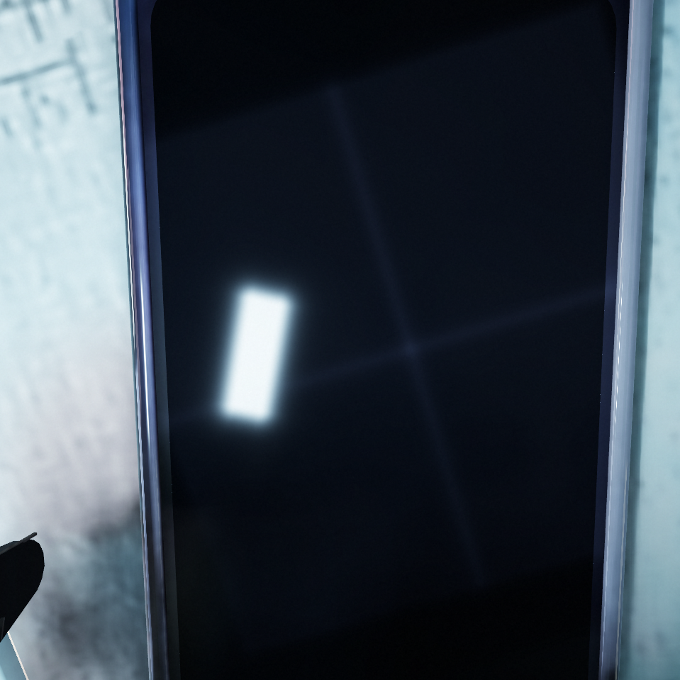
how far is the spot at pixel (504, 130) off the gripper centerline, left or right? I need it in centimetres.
1.6 centimeters right
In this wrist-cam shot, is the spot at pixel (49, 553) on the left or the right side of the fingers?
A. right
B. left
B
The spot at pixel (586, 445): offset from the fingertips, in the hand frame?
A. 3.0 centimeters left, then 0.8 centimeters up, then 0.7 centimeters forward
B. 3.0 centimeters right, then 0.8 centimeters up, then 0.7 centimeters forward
B
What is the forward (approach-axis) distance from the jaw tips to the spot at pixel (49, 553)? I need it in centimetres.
1.3 centimeters
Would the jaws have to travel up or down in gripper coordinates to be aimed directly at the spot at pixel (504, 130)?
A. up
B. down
A
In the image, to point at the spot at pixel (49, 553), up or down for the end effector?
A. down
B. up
A
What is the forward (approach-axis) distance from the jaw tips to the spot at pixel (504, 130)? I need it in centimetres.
1.5 centimeters
